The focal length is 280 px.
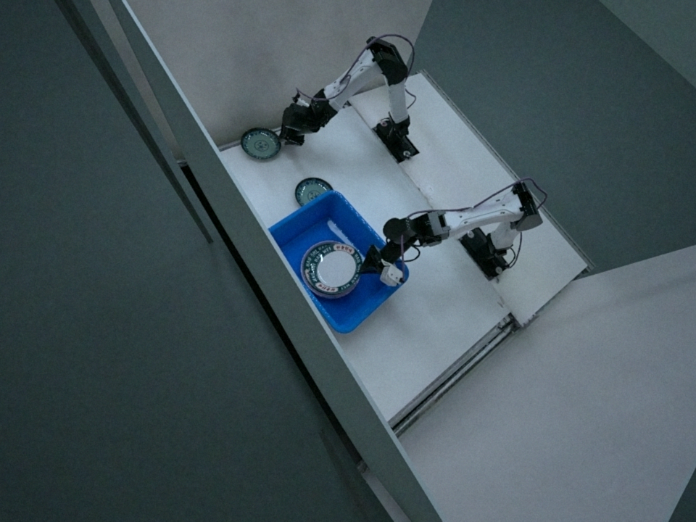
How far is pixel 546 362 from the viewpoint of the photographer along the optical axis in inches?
29.74

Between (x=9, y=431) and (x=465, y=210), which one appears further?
(x=9, y=431)

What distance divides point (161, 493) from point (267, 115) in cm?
172.2

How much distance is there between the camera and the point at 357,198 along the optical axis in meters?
1.10

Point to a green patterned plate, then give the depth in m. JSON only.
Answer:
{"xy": [259, 145], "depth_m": 1.083}

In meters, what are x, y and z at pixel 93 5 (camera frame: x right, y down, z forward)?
(-0.541, -0.543, 0.589)

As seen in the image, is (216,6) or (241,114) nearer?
(216,6)

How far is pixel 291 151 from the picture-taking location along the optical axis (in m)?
1.11

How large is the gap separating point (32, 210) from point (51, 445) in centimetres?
122.8

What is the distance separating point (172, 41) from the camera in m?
0.72

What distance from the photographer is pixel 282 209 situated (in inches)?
39.96

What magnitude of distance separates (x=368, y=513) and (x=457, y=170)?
1.24 metres

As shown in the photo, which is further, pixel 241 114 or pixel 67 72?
pixel 67 72

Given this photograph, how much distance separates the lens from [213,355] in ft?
4.89

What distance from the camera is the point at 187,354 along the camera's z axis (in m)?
1.47

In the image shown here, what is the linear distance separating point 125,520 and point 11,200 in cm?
175.6

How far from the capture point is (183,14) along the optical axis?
27.11 inches

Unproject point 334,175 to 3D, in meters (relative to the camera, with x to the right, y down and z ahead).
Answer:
(-0.055, -0.339, 1.113)
